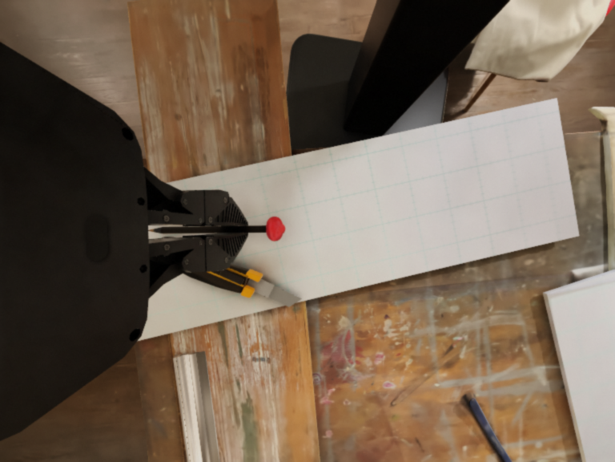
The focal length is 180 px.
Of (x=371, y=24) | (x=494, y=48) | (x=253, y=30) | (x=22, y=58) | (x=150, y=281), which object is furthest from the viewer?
(x=494, y=48)

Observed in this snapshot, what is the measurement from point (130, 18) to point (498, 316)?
0.667 metres

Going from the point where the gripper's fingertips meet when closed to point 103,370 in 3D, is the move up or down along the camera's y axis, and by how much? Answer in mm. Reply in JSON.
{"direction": "down", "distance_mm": 43}

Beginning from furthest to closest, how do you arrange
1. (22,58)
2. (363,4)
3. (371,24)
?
1. (363,4)
2. (371,24)
3. (22,58)

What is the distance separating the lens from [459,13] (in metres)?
0.275

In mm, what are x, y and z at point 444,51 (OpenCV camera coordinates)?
(251, -327, 334)

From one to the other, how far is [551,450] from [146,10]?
884mm

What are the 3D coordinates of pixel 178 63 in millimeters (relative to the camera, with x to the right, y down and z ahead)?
(-170, -220, 241)

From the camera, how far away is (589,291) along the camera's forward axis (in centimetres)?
27.5

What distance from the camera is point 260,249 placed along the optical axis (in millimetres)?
250

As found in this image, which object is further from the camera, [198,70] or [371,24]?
[371,24]

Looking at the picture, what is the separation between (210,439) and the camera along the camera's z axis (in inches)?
10.35

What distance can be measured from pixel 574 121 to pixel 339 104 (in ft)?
4.617

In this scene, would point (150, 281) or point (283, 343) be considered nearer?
point (150, 281)

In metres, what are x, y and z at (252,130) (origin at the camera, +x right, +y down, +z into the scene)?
(-0.075, -0.137, 0.248)

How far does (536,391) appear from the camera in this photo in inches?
11.48

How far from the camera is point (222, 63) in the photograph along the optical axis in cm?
24.3

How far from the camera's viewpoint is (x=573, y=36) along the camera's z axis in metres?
0.540

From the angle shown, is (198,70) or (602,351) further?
(602,351)

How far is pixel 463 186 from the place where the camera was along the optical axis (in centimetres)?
25.7

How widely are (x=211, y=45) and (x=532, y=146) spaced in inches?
18.19

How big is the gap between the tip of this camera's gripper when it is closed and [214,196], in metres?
0.068

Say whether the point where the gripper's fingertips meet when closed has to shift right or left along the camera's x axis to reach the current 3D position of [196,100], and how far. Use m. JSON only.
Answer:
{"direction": "left", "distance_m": 0.069}

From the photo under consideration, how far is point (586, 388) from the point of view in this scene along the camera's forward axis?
28.1 centimetres

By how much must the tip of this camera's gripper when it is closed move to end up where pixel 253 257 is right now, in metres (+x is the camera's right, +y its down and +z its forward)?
(0.005, 0.037, 0.049)

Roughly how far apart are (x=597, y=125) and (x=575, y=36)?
928 millimetres

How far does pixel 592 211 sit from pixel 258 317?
53.2cm
